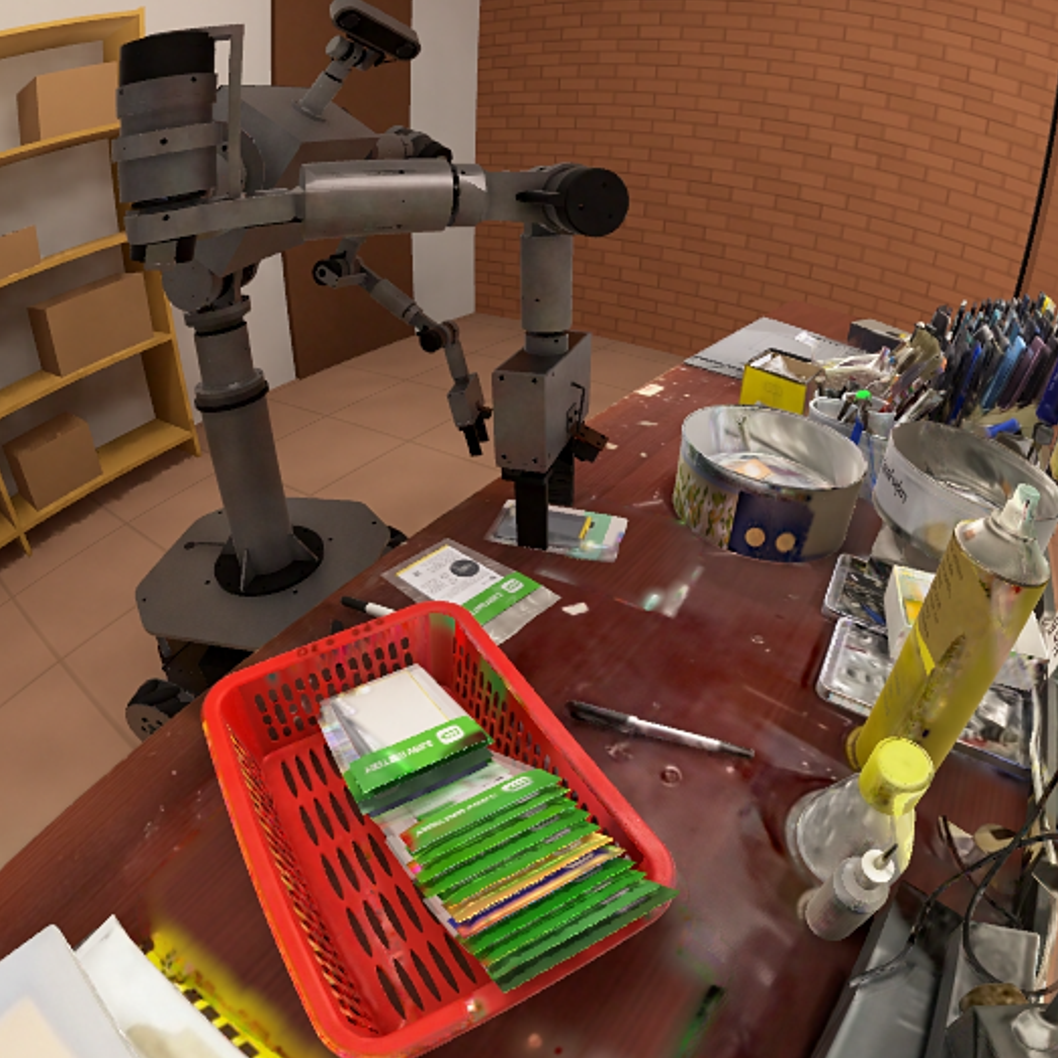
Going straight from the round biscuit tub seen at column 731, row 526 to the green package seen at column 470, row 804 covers 41.0 cm.
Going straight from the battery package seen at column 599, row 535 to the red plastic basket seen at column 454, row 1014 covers 49.7 cm.
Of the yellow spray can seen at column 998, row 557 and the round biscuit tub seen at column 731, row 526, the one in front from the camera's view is the yellow spray can.
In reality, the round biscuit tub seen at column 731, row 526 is 19.2 cm wide.
